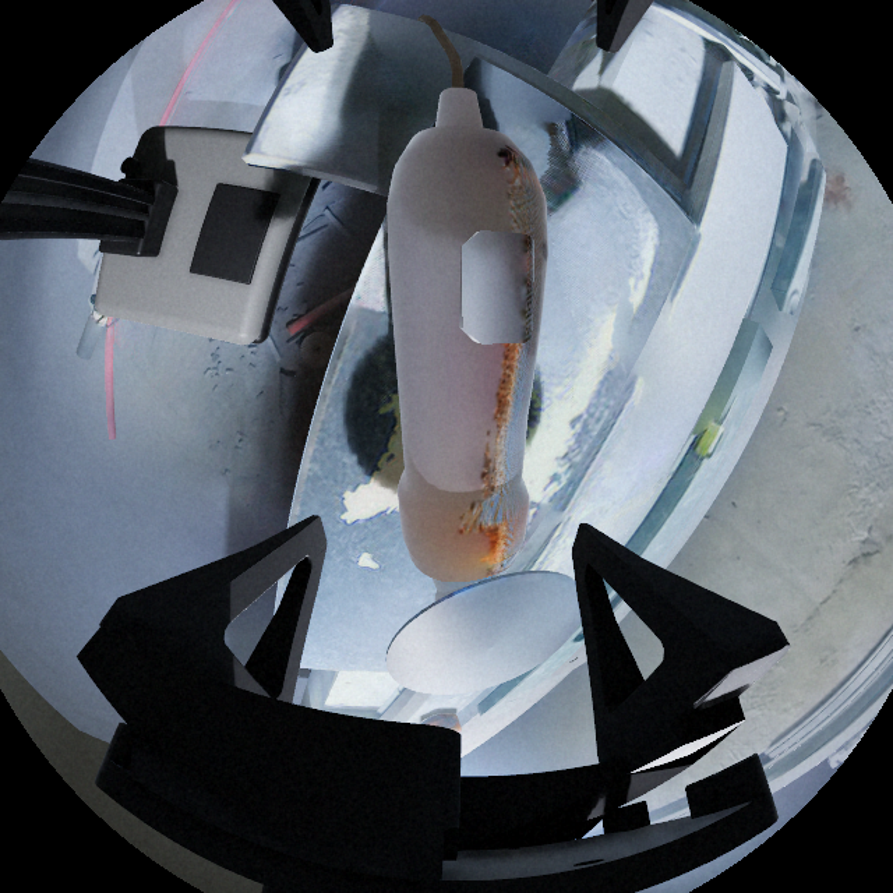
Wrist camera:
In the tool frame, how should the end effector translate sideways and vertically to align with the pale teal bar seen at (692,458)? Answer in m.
The sideways and vertical offset from the gripper's axis to the pale teal bar seen at (692,458) is 0.226 metres right and 0.056 metres down.
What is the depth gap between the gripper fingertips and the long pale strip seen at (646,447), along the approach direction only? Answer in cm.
Roughly 15.6 centimetres ahead of the tips.
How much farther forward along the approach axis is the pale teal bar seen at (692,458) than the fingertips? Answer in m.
Still 0.158 metres.
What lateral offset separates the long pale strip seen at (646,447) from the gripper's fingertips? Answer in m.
It comes to 0.166 metres right.
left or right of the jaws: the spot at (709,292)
Going by the photo, right.
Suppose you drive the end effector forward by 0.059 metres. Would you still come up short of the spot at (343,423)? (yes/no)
Yes
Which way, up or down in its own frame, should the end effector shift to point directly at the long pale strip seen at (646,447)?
For pointing at the long pale strip seen at (646,447), the required vertical shift in the end effector's frame is down.
